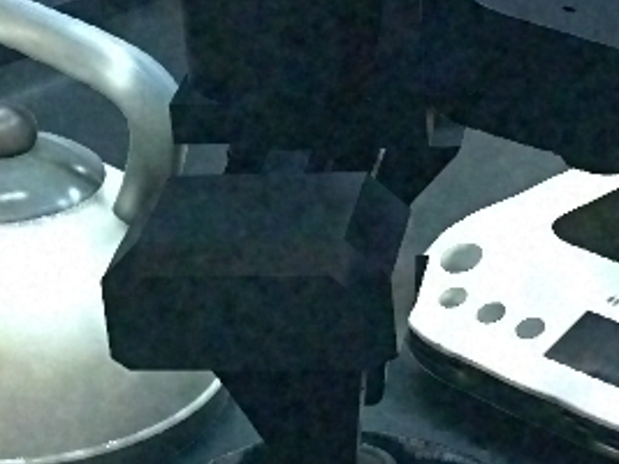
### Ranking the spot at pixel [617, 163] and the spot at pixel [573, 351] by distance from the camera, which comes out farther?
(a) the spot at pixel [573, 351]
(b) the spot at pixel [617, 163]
(a)

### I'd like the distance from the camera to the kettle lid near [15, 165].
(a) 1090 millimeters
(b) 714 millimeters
(b)

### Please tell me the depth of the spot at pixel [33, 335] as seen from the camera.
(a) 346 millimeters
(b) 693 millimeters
(b)

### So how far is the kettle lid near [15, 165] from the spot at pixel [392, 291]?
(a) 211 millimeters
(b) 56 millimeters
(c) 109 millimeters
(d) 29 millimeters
(a)

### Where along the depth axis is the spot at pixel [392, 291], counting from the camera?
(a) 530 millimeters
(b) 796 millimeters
(a)

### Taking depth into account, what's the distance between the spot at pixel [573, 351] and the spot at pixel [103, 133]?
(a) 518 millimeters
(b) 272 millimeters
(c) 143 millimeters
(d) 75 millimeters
(b)

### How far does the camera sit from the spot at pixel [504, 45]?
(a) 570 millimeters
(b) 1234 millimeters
(a)

